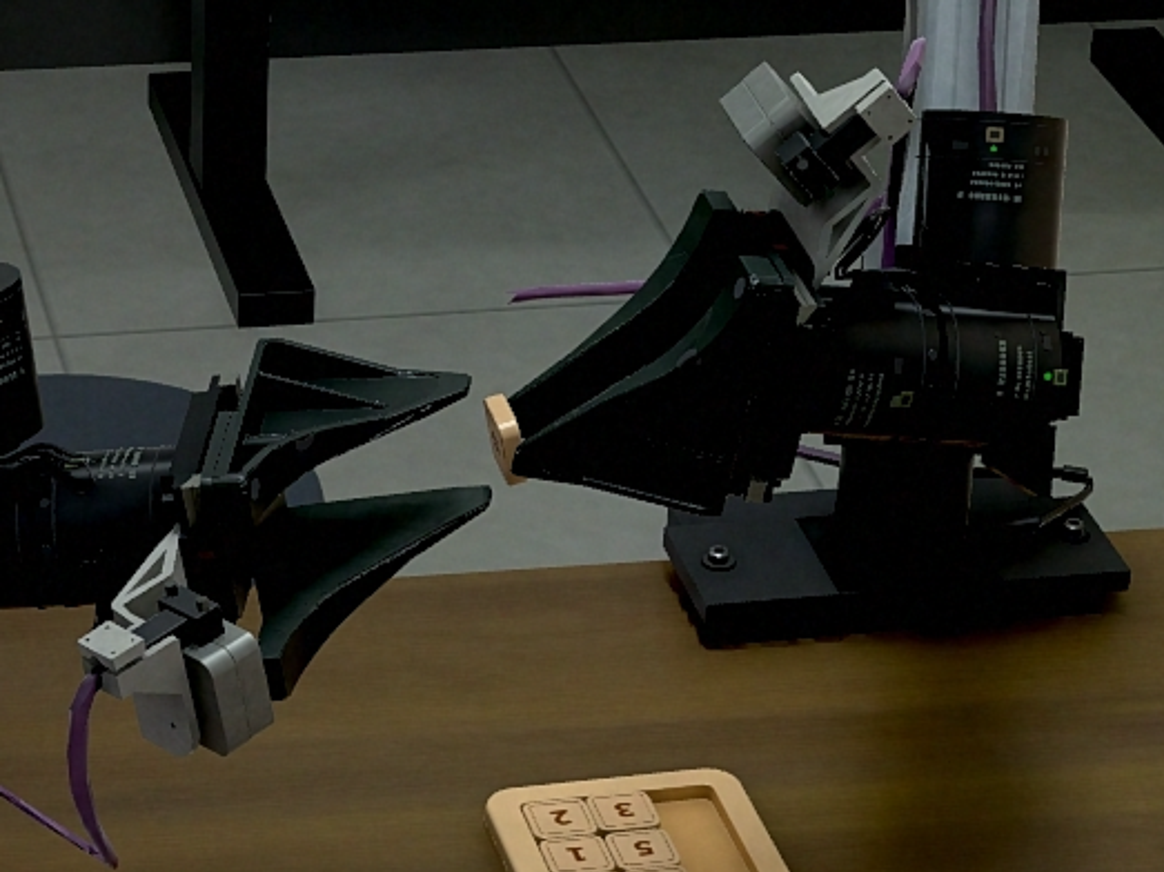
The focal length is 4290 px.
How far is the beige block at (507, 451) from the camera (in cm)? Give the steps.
Actual span ~ 3.4 cm
Endpoints: (497, 396), (514, 484)
Span in pixels = sqrt((514 - 497)**2 + (484 - 396)**2) = 90 px
Distance = focal length * actual span / span in pixels = 4290 * 3.4 / 90 = 162.1 cm
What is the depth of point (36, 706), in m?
1.891
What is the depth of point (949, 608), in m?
2.004
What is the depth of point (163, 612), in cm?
150.3
